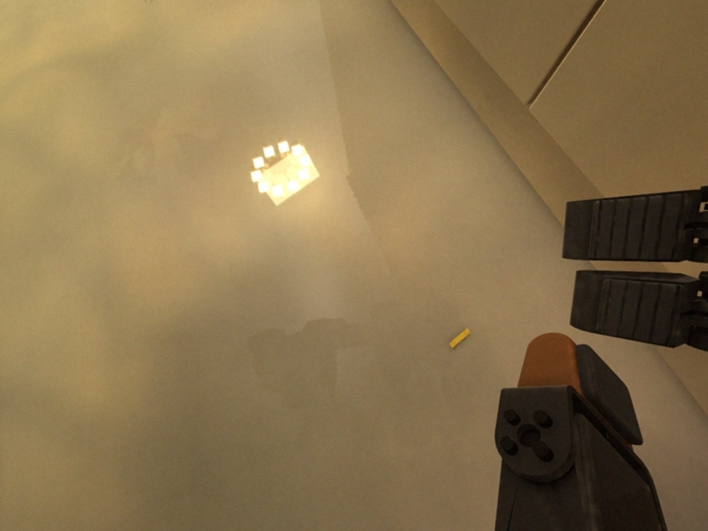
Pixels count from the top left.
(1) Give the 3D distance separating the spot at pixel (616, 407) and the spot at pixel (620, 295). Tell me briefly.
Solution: Roughly 4 centimeters in a straight line.
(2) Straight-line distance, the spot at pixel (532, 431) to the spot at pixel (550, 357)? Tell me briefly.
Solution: Looks like 3 centimeters.
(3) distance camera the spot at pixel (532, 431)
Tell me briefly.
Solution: Estimated at 6 centimeters.
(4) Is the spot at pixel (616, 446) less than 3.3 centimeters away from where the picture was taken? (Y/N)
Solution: N
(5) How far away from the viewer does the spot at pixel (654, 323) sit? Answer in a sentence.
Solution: It's 8 centimeters away.
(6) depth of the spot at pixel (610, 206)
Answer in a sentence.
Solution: I'd say 8 centimeters.
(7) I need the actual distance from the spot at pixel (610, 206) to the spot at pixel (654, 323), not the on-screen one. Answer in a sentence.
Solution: It's about 4 centimeters.
